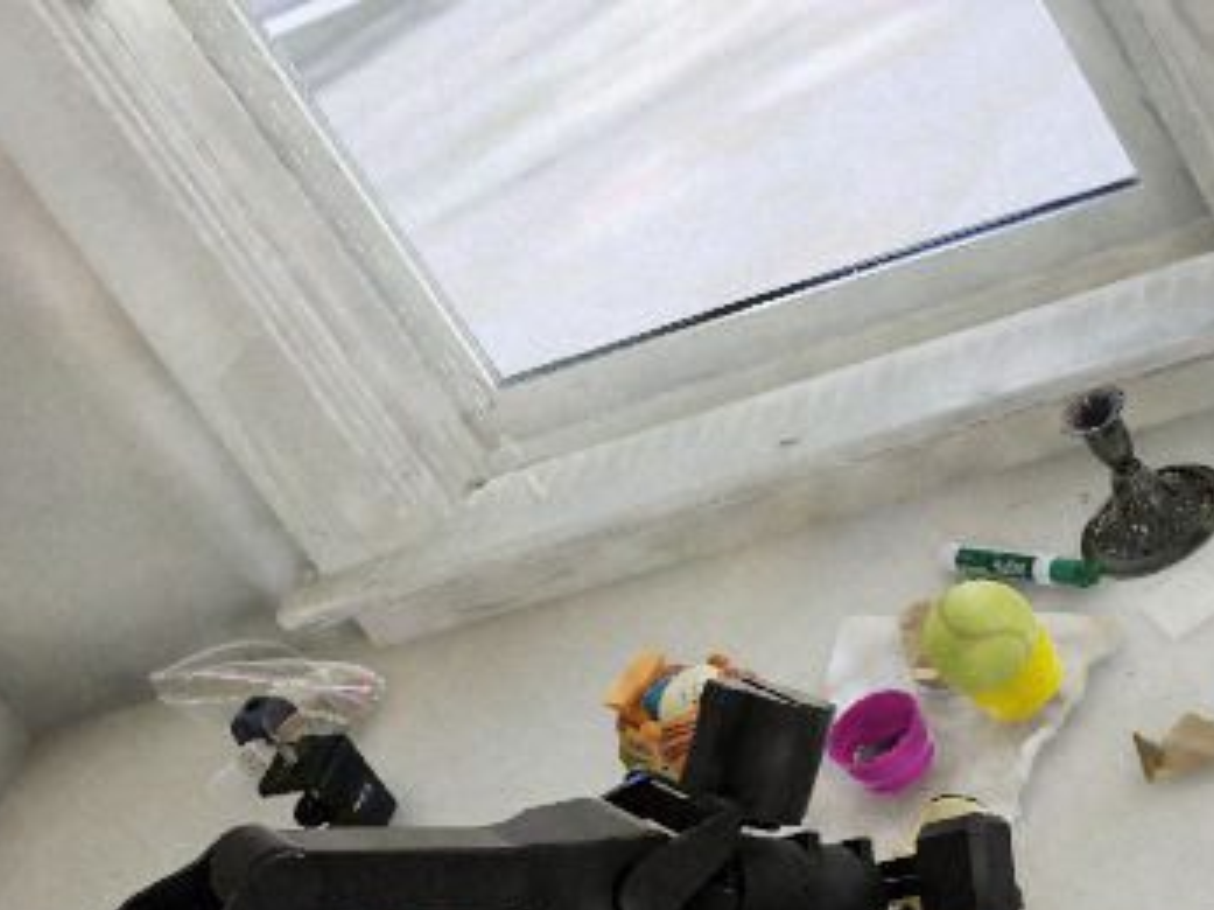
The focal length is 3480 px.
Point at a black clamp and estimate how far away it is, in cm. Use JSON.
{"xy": [309, 761], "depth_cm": 221.4}
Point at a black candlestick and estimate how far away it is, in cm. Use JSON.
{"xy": [1128, 495], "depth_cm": 200.6}
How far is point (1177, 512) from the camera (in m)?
2.005
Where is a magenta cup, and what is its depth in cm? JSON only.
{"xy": [883, 771], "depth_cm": 193.9}
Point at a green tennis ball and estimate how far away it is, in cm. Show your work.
Location: (977, 645)
Endpoints: (941, 675), (1021, 595)
Apparent span = sqrt((1021 - 941)^2 + (675 - 595)^2) = 113 px
True span: about 6.2 cm
Depth = focal length * true span / apparent span = 3480 * 6.2 / 113 = 190.9 cm
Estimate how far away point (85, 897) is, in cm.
238.9
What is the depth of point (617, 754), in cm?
216.1
